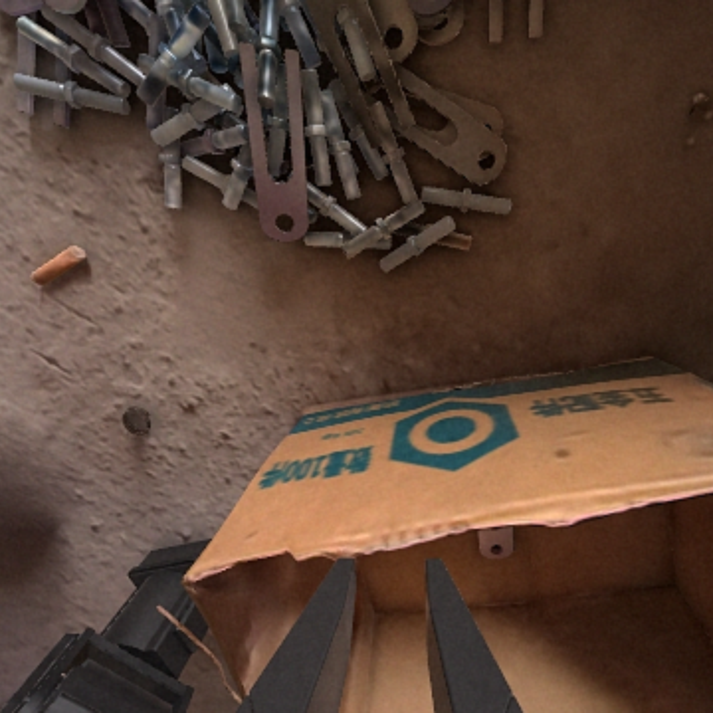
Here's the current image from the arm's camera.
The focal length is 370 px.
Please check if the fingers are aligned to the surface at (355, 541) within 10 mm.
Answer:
No.
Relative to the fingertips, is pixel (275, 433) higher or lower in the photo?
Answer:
Higher.
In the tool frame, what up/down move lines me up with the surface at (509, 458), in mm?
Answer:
10 down
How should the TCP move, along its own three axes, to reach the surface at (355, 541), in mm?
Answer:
15 left, 25 down, 33 forward
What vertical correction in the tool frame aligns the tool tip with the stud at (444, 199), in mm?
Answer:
95 up
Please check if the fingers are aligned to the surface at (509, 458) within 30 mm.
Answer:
No.
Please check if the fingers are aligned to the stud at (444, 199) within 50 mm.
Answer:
No.
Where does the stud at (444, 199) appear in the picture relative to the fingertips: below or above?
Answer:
Above.
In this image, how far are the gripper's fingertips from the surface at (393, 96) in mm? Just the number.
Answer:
204
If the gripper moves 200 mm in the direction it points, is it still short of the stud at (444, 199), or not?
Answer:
No.
